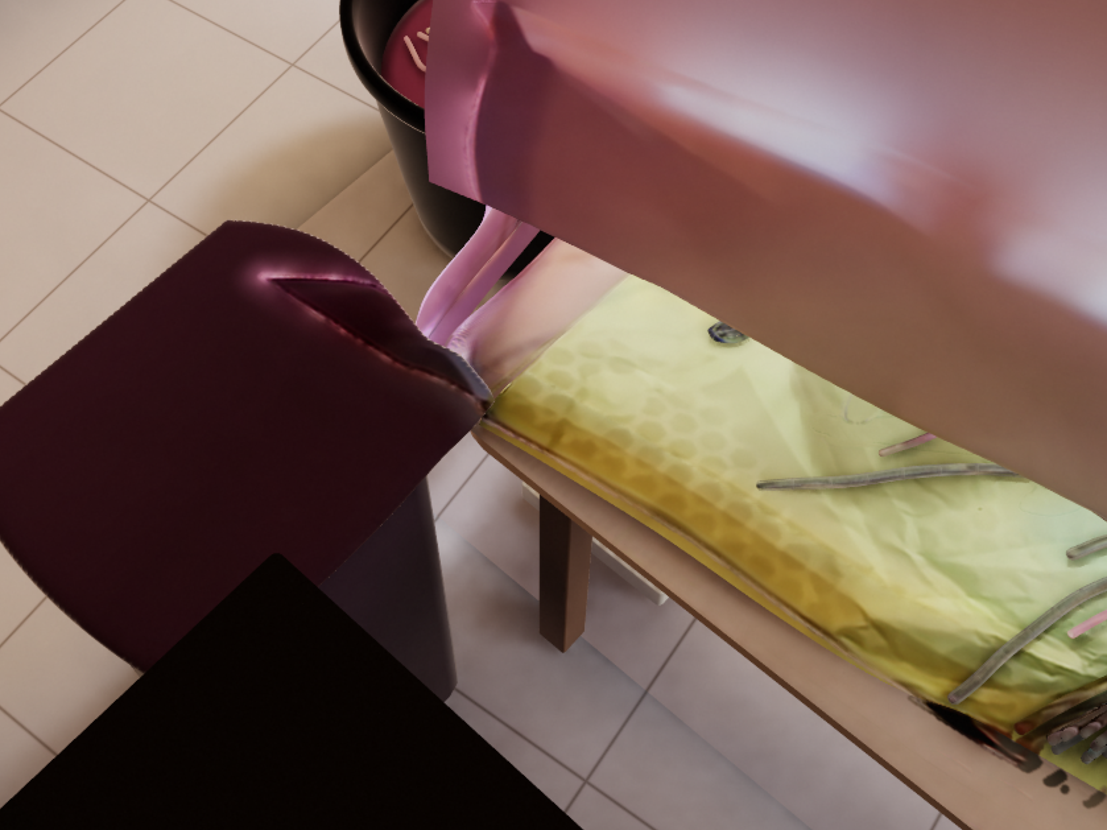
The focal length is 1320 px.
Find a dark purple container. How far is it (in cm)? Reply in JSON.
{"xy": [236, 469], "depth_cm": 94.9}
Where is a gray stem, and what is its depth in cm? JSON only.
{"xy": [962, 693], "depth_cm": 85.2}
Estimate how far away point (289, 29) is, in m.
1.904
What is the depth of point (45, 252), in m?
1.712
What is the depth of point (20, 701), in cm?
139.5
